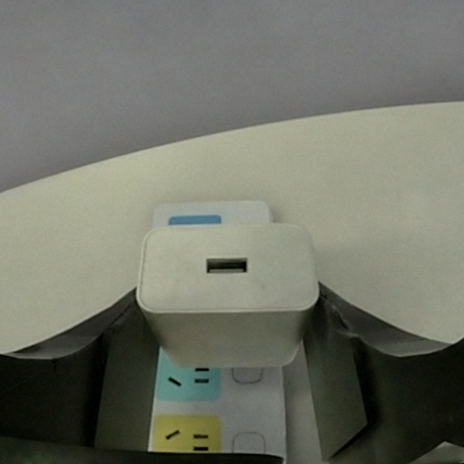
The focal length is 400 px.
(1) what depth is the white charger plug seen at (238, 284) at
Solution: 11.9 centimetres from the camera.
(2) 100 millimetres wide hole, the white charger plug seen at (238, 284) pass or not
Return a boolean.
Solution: True
